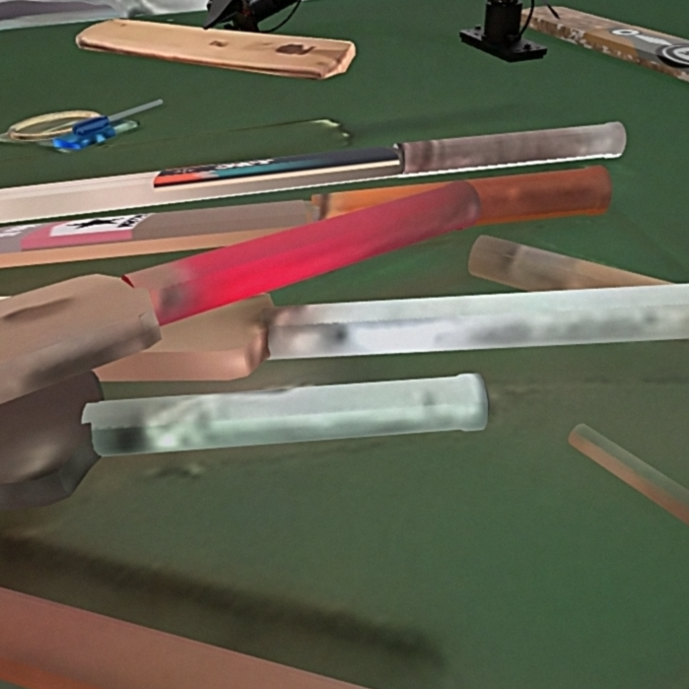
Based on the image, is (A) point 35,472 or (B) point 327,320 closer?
(A) point 35,472

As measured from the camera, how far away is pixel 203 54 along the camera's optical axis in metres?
1.101

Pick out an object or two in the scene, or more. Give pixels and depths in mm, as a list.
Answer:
- plain wooden bat (333, 62): 1000 mm
- cricket bat (33, 438): 335 mm

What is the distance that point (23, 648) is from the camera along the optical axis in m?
0.219

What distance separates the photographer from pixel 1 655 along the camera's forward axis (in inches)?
8.66

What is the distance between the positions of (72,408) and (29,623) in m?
0.145

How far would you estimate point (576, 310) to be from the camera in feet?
1.266

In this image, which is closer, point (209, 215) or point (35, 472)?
point (35, 472)

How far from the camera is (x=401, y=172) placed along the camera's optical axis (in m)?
0.617

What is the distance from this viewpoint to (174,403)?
34.8 centimetres

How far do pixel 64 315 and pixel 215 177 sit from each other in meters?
0.282

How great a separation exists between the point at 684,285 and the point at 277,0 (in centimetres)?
106.9

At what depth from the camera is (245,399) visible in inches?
13.77

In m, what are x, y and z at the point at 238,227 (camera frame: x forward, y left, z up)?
(0.497, 0.083, 0.091)

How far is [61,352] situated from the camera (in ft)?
1.044

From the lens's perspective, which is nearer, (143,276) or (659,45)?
(143,276)

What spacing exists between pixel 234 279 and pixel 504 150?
378 mm

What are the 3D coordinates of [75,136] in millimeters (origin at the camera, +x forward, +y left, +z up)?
(811, 340, 263)
